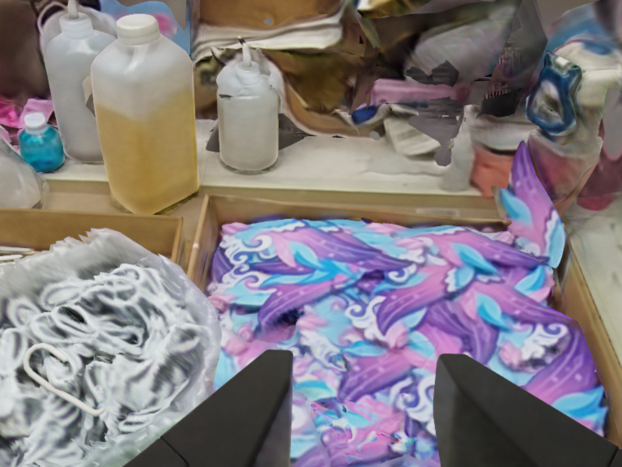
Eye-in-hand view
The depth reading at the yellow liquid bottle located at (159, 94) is 724 millimetres.
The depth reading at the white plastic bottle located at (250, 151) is 865 millimetres.
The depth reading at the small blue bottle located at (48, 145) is 852 millimetres.
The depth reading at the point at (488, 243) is 737 millimetres.
